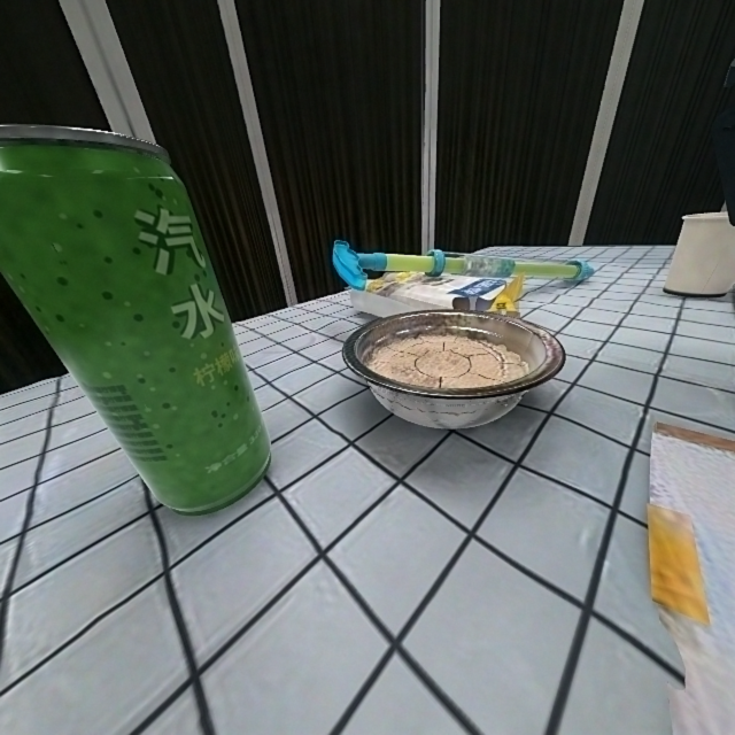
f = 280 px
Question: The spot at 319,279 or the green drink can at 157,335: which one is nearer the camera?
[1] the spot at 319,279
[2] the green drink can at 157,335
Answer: [2] the green drink can at 157,335

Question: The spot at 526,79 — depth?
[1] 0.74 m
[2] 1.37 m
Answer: [1] 0.74 m

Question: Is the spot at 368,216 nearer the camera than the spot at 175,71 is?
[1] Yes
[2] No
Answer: [2] No

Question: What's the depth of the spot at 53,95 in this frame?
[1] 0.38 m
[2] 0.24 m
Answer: [1] 0.38 m

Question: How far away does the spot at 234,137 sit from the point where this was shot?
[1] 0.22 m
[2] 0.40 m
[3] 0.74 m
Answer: [3] 0.74 m

